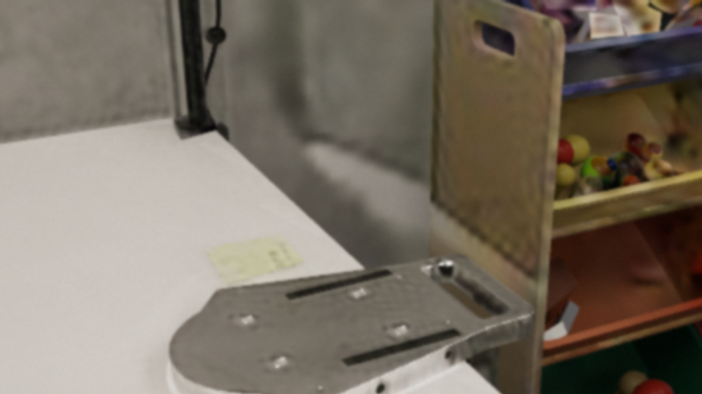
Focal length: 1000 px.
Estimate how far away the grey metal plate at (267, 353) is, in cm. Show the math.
Real size ≈ 28.0 cm
Opposite edges: (172, 374), (533, 319)
Apparent size = √((533 − 172)² + (374 − 319)²) = 365 px
Depth = focal length × real size ÷ apparent size = 1000 × 28.0 ÷ 365 = 76.7 cm
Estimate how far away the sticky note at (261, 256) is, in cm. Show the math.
Real size ≈ 7.6 cm
Opposite edges: (215, 266), (294, 250)
Apparent size = √((294 − 215)² + (266 − 250)²) = 81 px
Depth = focal length × real size ÷ apparent size = 1000 × 7.6 ÷ 81 = 93.8 cm
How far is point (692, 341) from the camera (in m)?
1.640
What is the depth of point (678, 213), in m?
1.605
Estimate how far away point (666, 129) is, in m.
1.578
